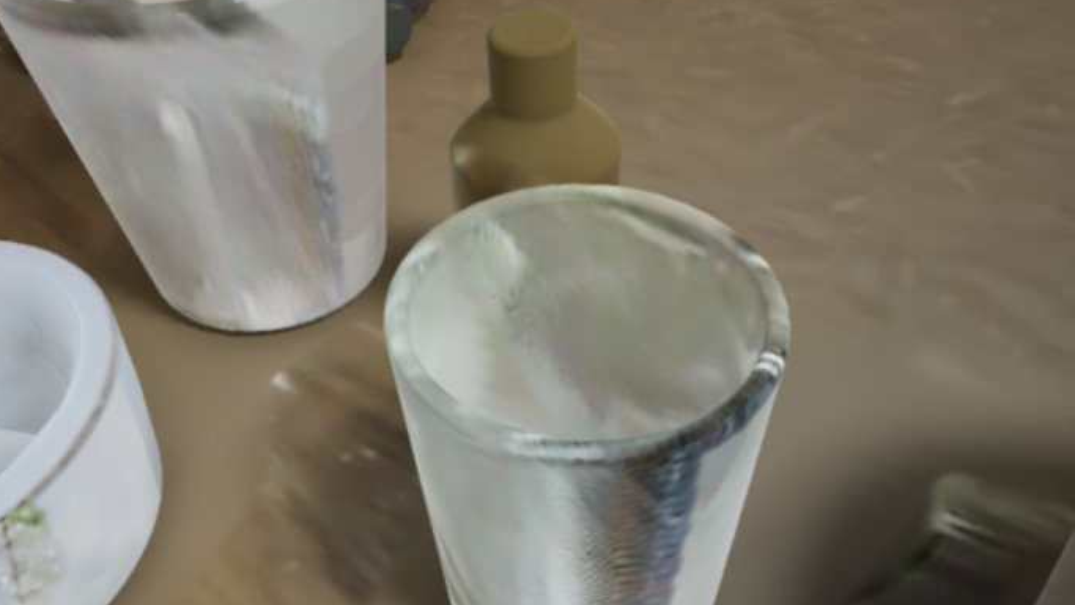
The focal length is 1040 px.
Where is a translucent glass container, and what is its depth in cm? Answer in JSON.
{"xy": [663, 334], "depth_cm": 17.2}
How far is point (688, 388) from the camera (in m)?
0.173
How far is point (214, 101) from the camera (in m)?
0.195
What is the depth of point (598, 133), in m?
0.202
